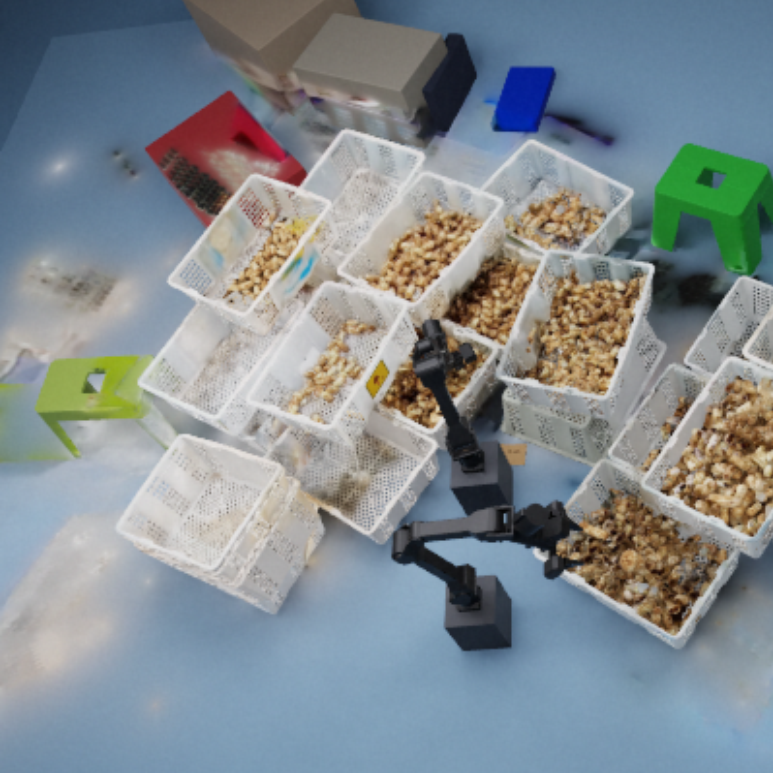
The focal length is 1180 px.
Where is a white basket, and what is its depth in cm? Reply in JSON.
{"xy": [287, 353], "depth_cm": 369.6}
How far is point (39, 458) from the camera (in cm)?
409.8
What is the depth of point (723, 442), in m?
3.147
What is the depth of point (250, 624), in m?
3.539
